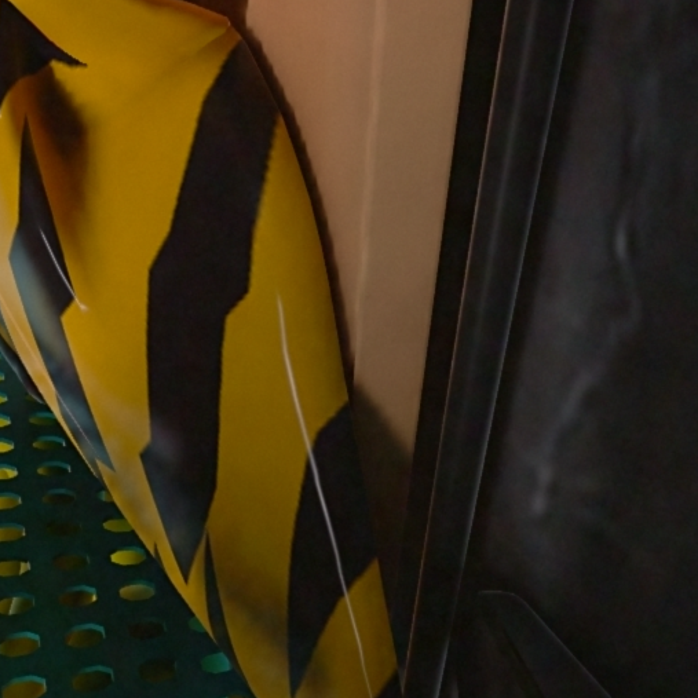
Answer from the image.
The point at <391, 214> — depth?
That's 0.074 m.
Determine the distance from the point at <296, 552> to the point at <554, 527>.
Approximately 0.026 m.
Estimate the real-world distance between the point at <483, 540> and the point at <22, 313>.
Roughly 0.064 m.
